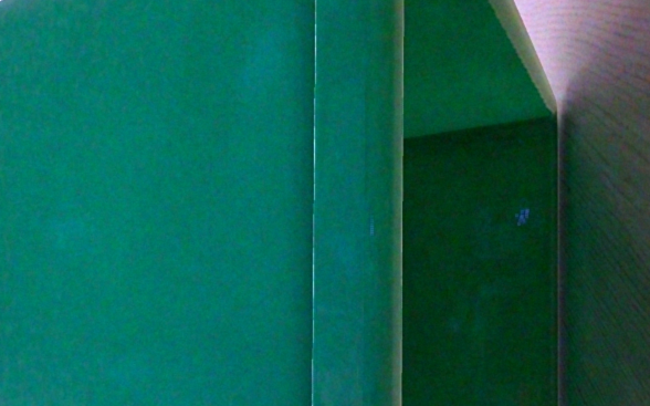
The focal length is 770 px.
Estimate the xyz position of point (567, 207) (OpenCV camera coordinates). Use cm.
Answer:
(15.3, 0.3, 48.3)

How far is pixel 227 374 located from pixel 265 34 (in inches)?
2.63

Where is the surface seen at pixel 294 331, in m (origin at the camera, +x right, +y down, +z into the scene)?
(-0.006, 0.024, 0.144)

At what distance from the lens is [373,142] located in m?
0.13

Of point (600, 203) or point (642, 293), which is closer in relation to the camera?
point (642, 293)

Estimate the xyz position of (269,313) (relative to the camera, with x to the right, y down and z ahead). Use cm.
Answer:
(-1.1, 2.1, 14.7)

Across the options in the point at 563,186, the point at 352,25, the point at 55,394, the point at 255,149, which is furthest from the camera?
the point at 563,186

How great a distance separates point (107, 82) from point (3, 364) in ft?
0.24

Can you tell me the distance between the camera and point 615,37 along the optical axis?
1.250 ft

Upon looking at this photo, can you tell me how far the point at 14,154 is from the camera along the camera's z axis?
0.18 metres

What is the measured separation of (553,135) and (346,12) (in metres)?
0.40

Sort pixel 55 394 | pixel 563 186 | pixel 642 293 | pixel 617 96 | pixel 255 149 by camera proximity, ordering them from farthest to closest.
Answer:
pixel 563 186
pixel 617 96
pixel 642 293
pixel 55 394
pixel 255 149

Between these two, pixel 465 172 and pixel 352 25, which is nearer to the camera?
pixel 352 25

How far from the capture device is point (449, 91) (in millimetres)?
381

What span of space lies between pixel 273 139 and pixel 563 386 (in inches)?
15.86

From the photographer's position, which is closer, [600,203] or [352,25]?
[352,25]

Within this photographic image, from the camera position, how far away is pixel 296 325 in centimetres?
14.4

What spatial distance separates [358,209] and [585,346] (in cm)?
35.1

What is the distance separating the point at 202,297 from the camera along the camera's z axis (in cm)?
15.5

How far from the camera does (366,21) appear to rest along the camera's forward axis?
127 millimetres

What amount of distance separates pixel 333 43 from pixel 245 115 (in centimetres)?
3.0

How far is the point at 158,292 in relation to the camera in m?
0.16

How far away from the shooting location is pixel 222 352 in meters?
0.15
